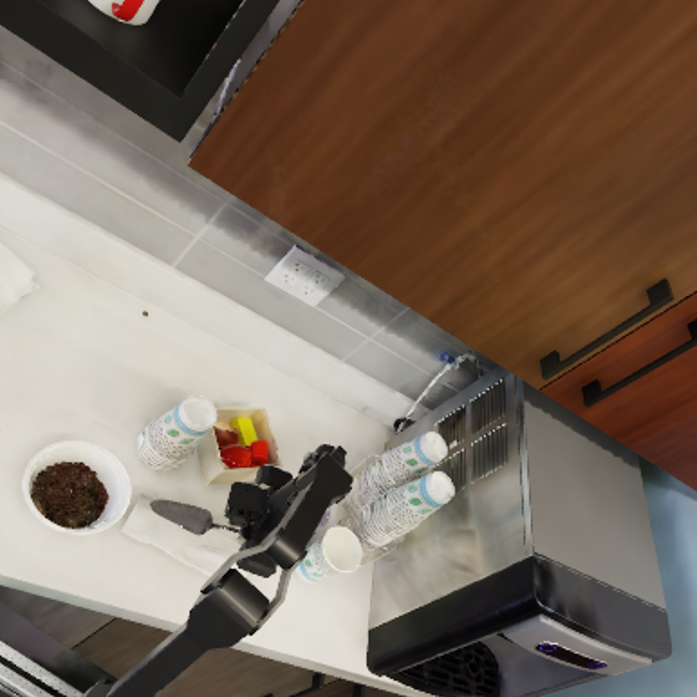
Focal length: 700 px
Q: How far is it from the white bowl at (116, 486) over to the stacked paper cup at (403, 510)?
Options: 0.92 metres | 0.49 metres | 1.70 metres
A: 0.49 metres
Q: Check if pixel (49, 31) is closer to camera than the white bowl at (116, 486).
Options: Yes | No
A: Yes
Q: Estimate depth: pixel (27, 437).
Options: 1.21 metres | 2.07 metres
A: 1.21 metres
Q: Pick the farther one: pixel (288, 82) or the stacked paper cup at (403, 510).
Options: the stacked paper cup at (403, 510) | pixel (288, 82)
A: the stacked paper cup at (403, 510)
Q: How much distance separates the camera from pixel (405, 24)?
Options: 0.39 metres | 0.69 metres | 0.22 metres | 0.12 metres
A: 0.69 metres
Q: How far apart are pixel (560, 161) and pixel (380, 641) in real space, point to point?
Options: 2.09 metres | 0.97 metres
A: 0.97 metres
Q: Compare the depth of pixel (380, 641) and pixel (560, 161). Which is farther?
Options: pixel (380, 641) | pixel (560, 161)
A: pixel (380, 641)
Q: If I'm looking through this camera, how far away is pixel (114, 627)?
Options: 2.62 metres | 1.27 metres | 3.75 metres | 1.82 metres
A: 1.27 metres
